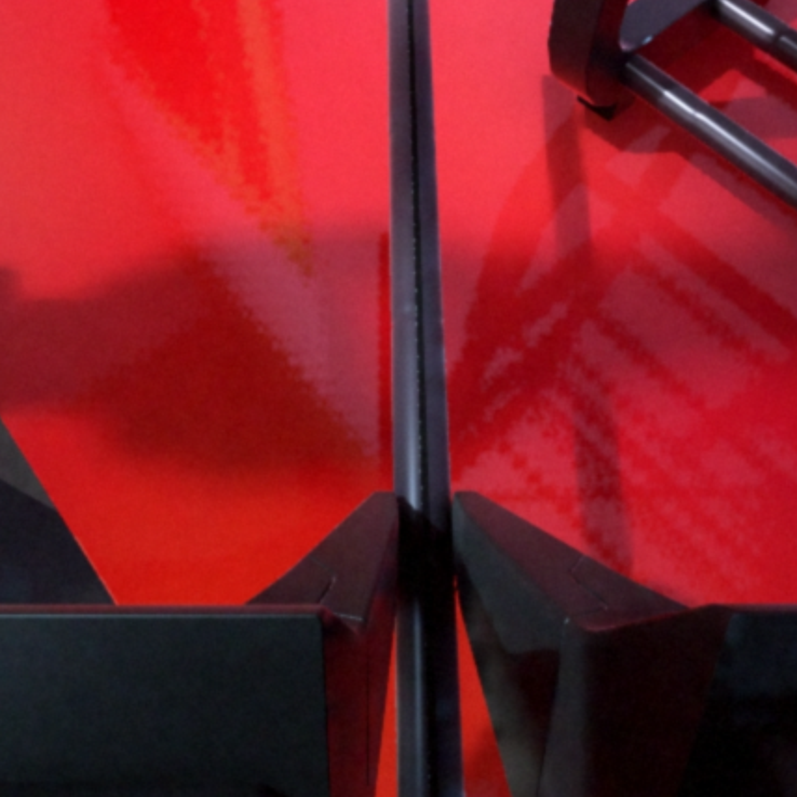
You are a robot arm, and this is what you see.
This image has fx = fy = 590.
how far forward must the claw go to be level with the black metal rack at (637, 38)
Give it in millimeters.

Estimated 182 millimeters.

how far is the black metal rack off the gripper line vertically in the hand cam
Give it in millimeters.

Move 115 millimeters up.

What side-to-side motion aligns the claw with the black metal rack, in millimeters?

Best guess: 95 millimeters right.

